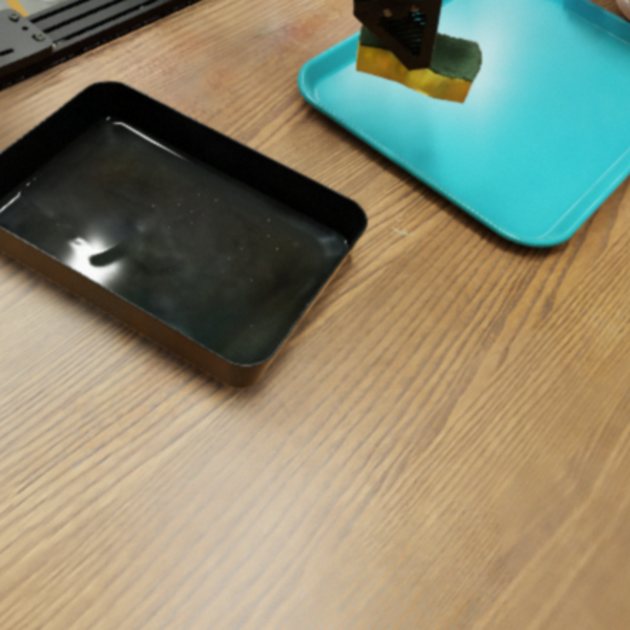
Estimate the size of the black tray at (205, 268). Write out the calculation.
Physical size: about 26.7 cm
Edge pixels: (24, 135), (312, 305)
Size in pixels = sqrt((312 - 24)^2 + (305 - 135)^2) = 334 px
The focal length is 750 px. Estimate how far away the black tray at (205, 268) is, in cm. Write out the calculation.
Distance from the camera = focal length * physical size / size in pixels = 750 * 26.7 / 334 = 60.0 cm
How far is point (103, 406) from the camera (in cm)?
51.1
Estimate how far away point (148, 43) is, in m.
0.76
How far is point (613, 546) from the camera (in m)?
0.50
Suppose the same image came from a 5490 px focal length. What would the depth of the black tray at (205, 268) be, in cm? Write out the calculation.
Distance from the camera = focal length * physical size / size in pixels = 5490 * 26.7 / 334 = 438.9 cm
